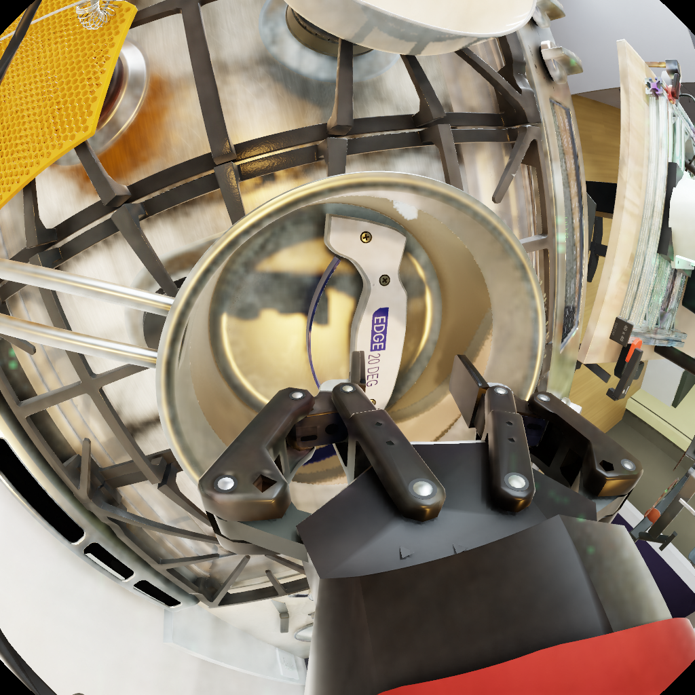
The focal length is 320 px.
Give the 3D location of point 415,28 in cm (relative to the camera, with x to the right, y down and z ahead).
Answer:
(3.3, -15.6, 9.9)

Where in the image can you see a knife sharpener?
[377, 315]

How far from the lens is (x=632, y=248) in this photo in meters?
0.373

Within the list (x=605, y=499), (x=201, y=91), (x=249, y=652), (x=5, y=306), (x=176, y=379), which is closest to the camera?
(x=605, y=499)

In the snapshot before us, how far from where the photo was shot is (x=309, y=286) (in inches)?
7.73

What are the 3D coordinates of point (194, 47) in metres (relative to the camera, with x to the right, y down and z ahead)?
(-0.094, -0.185, 0.120)

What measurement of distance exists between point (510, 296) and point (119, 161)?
305mm

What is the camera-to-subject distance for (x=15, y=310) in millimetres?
185

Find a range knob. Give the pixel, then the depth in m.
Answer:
[552, 62], 0.178 m

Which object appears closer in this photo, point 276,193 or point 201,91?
point 201,91

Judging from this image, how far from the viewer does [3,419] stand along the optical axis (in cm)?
16.1

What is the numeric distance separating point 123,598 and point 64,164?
518mm

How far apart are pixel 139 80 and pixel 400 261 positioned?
0.881 ft

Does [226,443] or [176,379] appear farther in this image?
[226,443]

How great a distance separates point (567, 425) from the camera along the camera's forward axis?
9.8 cm

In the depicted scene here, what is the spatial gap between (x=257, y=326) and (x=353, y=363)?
3.16 inches

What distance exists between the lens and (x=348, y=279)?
0.660 ft

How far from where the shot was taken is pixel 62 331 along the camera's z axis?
0.083 metres

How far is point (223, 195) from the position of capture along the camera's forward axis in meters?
0.168
